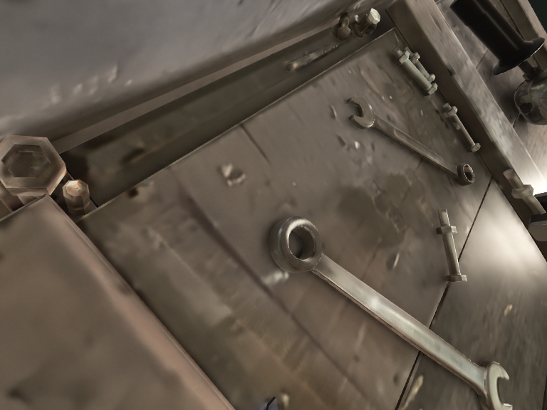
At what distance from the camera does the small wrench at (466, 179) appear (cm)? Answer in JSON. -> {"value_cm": 29.6}
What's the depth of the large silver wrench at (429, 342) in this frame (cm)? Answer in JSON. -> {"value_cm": 20.9}
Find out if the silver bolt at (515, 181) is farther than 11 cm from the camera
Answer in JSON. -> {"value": true}
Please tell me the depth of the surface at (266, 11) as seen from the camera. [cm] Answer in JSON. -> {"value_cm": 19.4}
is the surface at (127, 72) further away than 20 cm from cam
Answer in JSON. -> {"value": false}
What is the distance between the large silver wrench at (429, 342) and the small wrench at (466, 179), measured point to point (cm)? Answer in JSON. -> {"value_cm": 16.8}
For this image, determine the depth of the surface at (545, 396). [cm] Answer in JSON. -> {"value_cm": 29.2}
